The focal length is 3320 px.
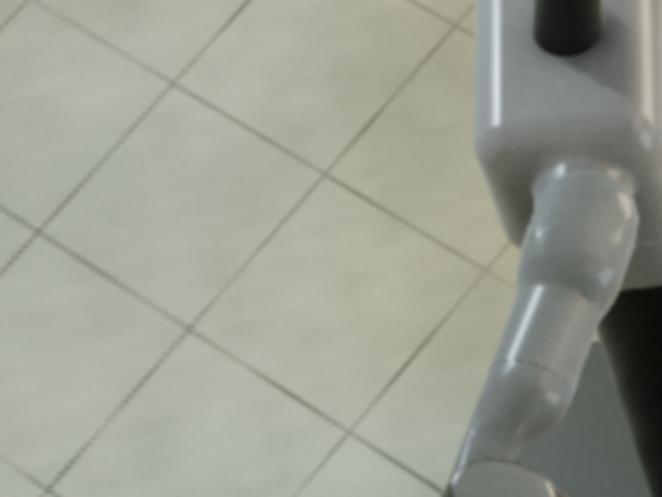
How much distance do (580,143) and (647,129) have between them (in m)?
0.07

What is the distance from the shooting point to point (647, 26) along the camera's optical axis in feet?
11.28

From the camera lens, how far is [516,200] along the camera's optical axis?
345.0 cm

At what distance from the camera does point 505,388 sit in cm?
325.1

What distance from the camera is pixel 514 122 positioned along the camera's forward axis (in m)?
3.40

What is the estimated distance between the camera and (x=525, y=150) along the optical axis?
3390mm

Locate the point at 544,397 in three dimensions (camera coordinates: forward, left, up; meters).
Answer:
(3.248, -0.209, -0.146)

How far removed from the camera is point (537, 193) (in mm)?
3397

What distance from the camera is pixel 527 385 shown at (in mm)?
3246

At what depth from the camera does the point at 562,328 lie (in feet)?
10.76

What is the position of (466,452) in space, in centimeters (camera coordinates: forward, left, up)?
(323.8, -13.2, -19.9)

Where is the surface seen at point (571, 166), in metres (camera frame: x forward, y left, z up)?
(3.375, -0.245, 0.084)

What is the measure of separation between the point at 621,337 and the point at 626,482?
59.1 centimetres

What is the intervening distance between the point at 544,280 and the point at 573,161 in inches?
5.65

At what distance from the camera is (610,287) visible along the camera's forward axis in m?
3.32
